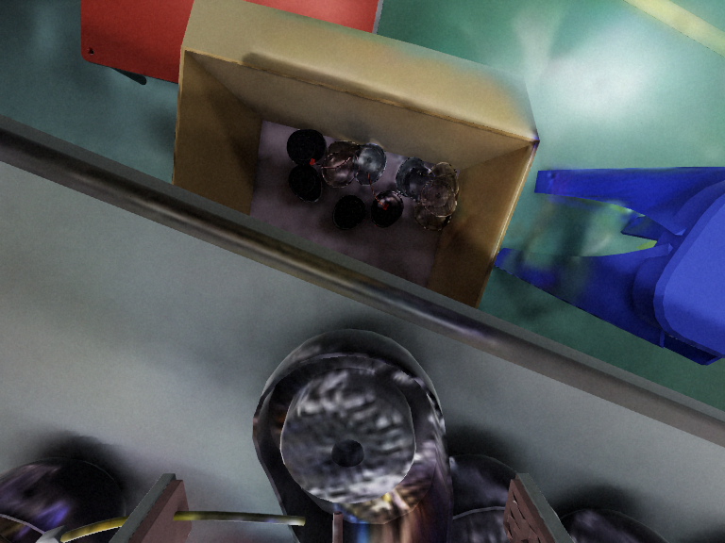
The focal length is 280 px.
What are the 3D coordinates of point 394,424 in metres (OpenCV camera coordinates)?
(0.010, 0.048, 0.086)

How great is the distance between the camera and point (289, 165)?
60.6 cm

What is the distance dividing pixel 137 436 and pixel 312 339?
0.368 ft

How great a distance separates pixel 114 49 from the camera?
1.813 ft

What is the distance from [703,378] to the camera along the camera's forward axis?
1.02 metres

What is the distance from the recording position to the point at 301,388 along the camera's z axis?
0.315 ft

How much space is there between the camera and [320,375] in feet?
0.31

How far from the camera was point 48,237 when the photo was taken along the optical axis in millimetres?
112

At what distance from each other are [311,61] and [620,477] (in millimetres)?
462

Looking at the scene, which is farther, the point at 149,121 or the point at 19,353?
the point at 149,121

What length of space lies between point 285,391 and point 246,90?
1.567 feet

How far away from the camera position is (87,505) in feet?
0.39

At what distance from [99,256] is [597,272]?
0.77 meters

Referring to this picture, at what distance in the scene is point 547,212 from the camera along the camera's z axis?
882 millimetres

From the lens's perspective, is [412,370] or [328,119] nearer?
[412,370]

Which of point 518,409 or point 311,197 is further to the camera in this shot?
point 311,197

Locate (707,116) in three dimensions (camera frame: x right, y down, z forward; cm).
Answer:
(102.1, -45.9, 81.5)
